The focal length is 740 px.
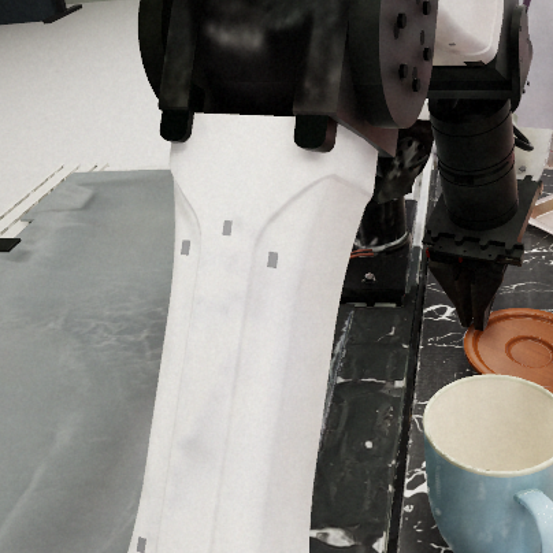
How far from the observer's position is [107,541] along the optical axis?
52.3 cm

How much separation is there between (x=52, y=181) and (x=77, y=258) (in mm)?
306

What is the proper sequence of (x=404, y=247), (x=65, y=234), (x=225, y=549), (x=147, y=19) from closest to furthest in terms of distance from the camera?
(x=225, y=549) → (x=147, y=19) → (x=404, y=247) → (x=65, y=234)

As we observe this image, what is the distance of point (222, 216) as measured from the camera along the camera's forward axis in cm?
24.5

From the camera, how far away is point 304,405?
0.256m

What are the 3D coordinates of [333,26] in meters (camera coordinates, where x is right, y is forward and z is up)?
(0.018, 0.229, 0.077)

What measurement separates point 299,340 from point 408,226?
0.579 meters

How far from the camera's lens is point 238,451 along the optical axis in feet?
0.782

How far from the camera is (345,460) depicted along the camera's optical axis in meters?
0.561

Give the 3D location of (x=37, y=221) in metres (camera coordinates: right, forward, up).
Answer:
(-0.323, 1.021, 0.075)

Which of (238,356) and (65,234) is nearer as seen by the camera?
(238,356)

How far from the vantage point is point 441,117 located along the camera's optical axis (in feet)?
1.683

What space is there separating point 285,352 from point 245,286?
0.082 feet

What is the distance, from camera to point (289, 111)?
256 mm

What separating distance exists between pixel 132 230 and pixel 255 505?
75.1 cm

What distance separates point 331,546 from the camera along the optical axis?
0.494 metres

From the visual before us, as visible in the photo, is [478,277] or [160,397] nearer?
[160,397]
